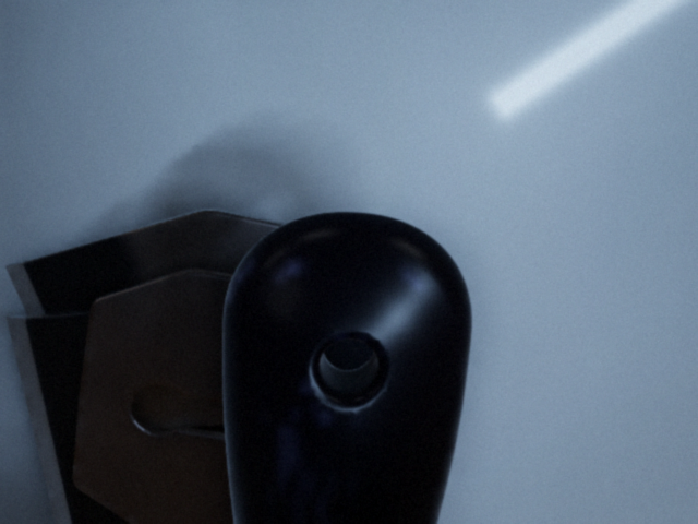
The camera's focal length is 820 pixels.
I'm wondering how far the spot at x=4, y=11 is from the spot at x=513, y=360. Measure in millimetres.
~85 mm
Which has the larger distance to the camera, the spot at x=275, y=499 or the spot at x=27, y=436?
The spot at x=27, y=436
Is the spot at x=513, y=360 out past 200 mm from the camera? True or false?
False
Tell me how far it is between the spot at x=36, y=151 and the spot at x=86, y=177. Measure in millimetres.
~7 mm
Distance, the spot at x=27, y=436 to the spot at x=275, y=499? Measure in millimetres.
~60 mm
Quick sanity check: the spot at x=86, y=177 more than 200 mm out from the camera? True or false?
False
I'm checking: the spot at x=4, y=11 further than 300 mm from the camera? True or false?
False
